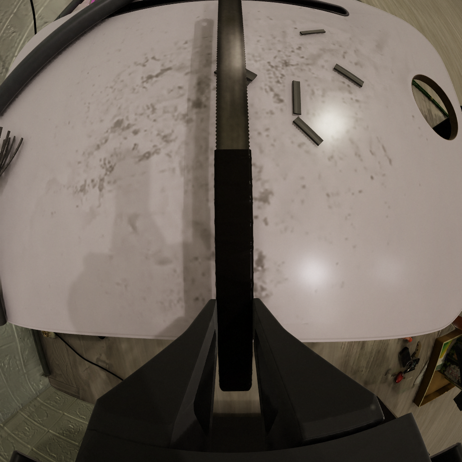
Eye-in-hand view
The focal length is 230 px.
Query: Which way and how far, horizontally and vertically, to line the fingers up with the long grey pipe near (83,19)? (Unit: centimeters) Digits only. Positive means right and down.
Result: -15.8, -22.9
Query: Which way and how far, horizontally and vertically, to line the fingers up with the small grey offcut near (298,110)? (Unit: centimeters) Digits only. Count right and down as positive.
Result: +4.8, -9.8
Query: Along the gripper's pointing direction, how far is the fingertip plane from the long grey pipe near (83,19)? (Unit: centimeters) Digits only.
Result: 12.9
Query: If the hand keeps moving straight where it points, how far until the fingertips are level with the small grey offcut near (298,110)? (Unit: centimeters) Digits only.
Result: 9.1
